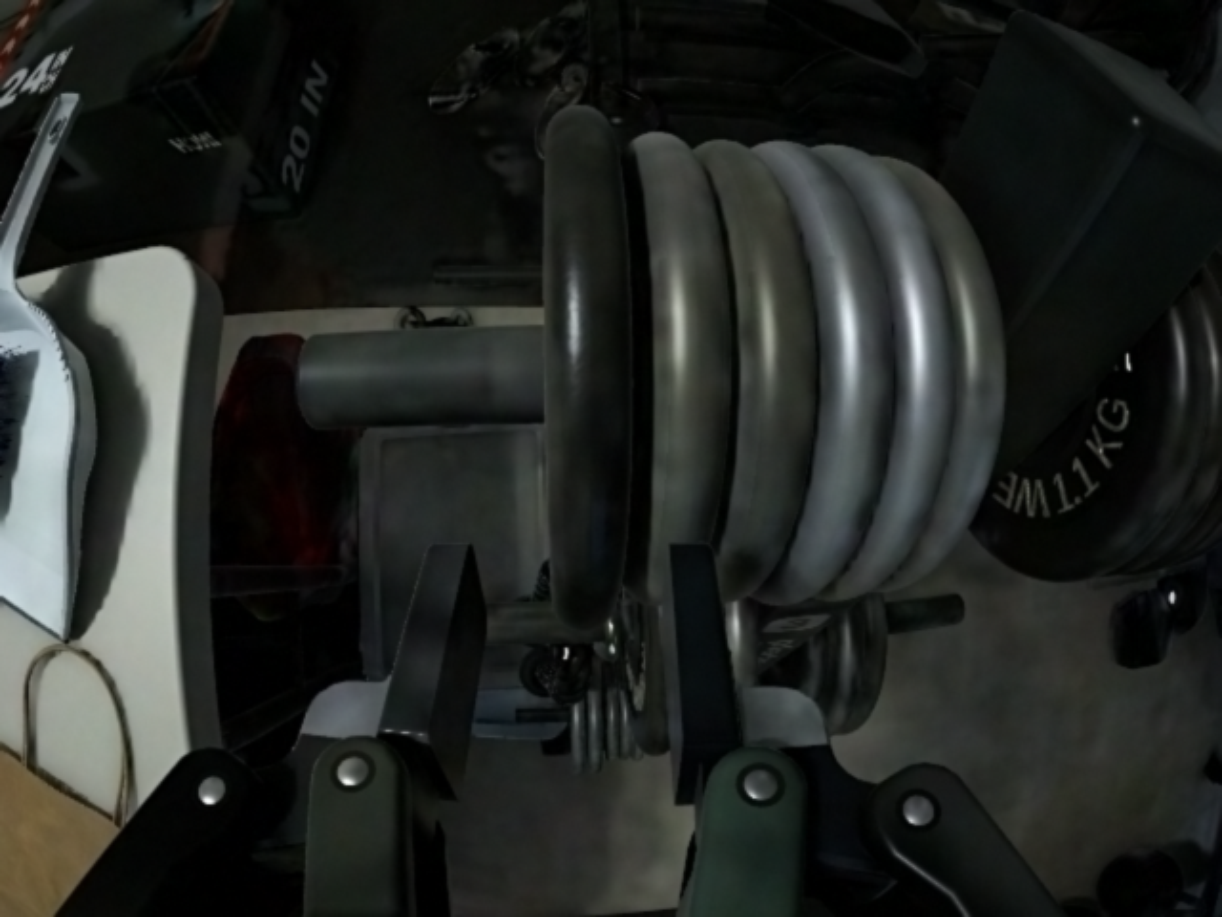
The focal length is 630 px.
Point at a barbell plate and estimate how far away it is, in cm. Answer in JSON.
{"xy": [596, 308], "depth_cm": 9.7}
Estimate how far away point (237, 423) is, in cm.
89.9
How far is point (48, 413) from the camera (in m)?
0.297
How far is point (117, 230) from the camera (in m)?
1.130
